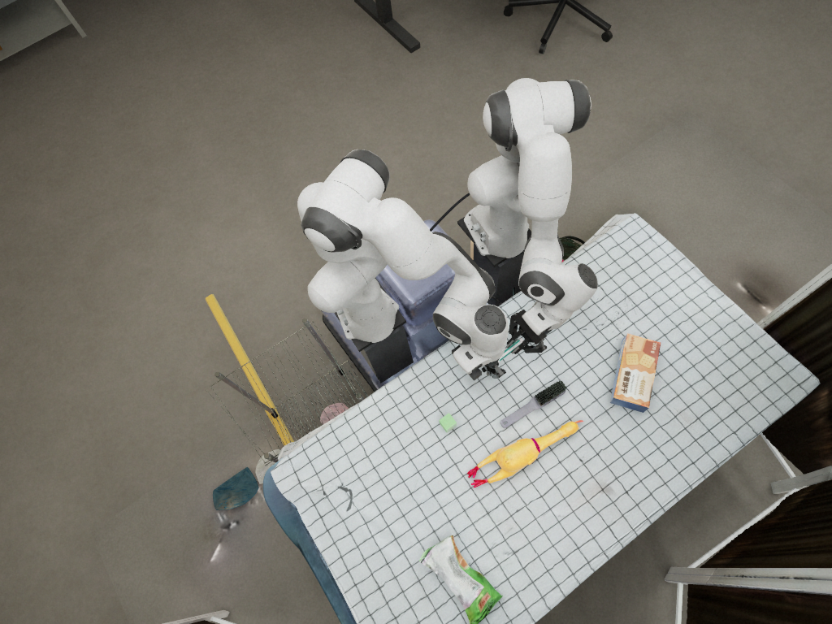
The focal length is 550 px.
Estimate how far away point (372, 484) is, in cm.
149.0
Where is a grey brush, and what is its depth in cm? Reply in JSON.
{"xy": [553, 388], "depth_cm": 152.3}
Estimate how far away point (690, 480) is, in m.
1.427
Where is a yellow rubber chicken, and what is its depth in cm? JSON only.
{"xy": [507, 457], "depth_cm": 142.6}
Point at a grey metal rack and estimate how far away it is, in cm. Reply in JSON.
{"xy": [306, 323], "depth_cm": 185.9}
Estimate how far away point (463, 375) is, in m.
1.592
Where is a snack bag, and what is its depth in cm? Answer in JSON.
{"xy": [464, 587], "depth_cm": 131.7}
